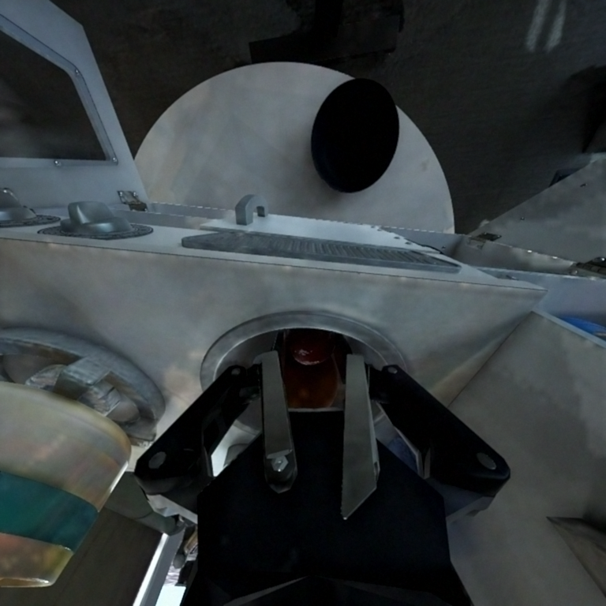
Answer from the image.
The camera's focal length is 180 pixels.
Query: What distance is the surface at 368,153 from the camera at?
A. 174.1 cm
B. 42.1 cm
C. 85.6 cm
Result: B. 42.1 cm
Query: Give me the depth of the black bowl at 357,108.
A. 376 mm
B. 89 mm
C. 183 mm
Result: A. 376 mm
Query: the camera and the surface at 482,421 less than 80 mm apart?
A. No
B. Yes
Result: A. No
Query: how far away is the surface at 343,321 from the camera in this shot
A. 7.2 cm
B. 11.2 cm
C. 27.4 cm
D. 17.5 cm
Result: B. 11.2 cm
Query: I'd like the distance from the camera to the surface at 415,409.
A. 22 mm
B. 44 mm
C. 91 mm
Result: C. 91 mm
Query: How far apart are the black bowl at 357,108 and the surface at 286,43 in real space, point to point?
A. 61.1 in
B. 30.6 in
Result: B. 30.6 in
